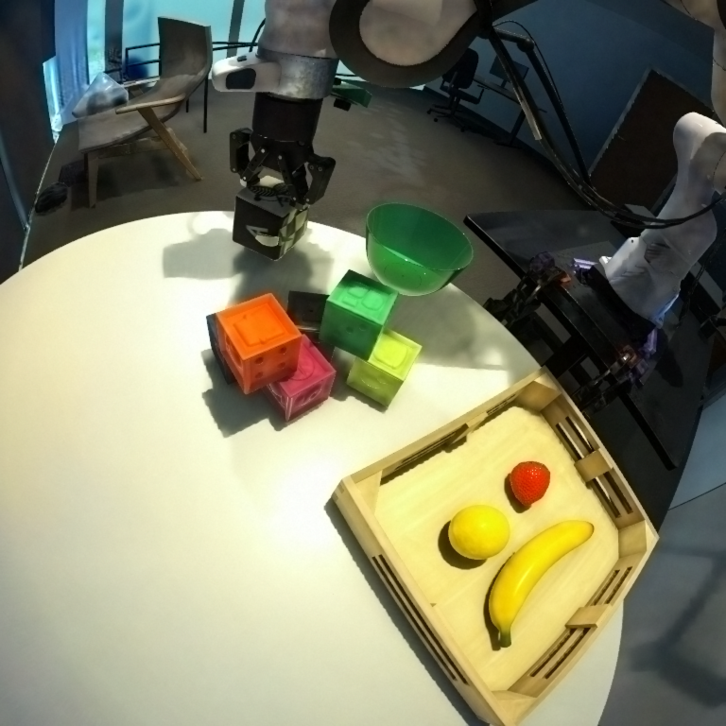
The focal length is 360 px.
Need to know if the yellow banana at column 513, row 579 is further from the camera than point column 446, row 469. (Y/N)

N

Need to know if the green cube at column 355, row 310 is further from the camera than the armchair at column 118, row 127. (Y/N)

N

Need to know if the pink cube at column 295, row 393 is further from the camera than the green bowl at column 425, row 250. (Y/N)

N

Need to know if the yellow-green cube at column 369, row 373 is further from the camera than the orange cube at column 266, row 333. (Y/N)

Y

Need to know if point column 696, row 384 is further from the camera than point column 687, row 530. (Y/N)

N

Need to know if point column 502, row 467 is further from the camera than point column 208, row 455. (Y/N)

Y

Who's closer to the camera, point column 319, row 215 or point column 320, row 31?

Point column 320, row 31

